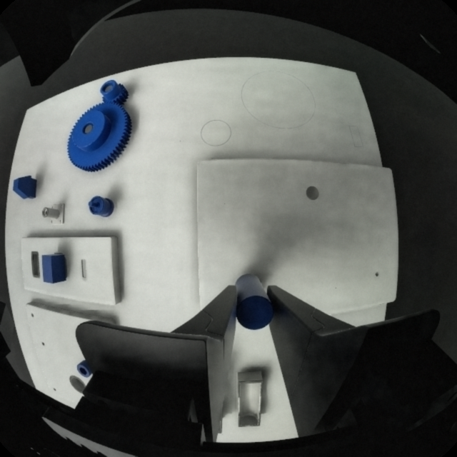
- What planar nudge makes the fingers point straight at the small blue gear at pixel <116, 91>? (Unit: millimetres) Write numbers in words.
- Left: one hundred four millimetres, up: one hundred thirty-eight millimetres
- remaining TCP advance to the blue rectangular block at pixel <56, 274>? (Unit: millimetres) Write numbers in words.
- Seventeen millimetres
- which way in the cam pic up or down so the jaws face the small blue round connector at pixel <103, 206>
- Up
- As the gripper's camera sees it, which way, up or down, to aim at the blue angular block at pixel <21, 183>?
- Up
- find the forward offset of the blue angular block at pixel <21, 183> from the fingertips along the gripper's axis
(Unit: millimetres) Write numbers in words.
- Thirty-four millimetres
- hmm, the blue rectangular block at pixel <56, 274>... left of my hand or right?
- Left
